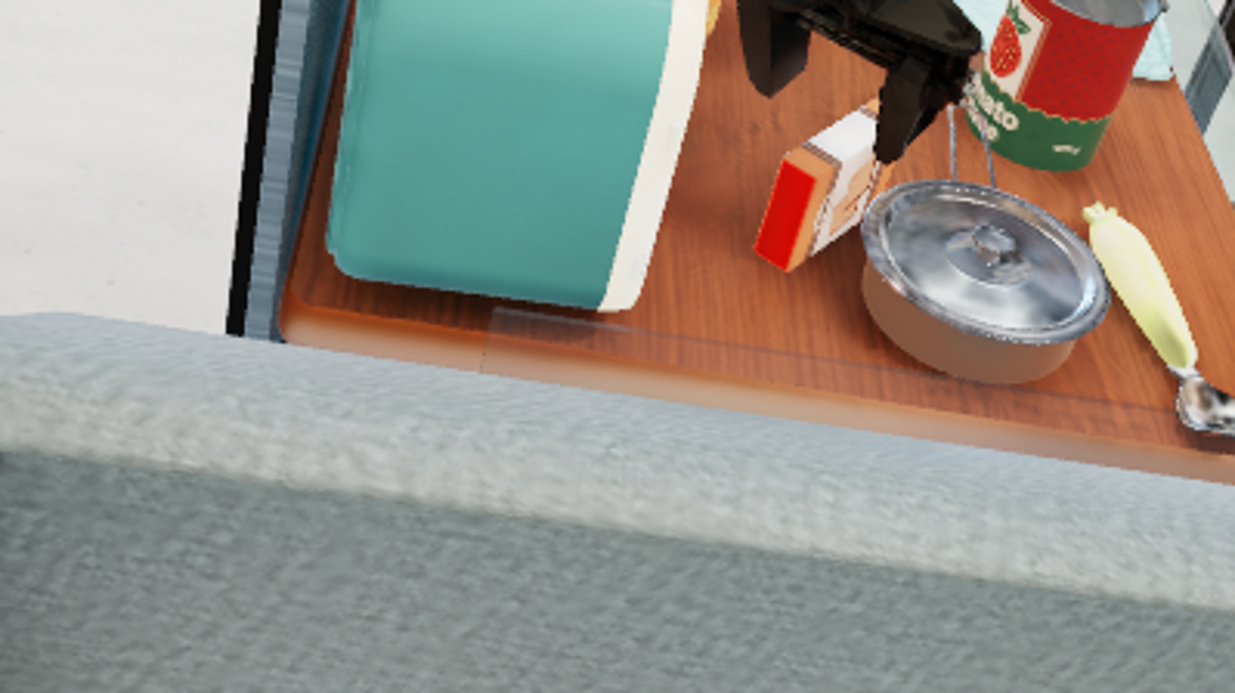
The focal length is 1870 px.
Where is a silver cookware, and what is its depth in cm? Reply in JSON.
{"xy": [1026, 286], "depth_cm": 72.2}
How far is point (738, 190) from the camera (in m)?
0.78
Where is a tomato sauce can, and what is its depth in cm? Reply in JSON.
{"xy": [1032, 100], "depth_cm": 83.1}
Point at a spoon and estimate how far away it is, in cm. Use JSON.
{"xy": [1125, 242], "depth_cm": 78.3}
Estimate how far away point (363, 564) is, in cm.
53.4
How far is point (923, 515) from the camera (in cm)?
48.0
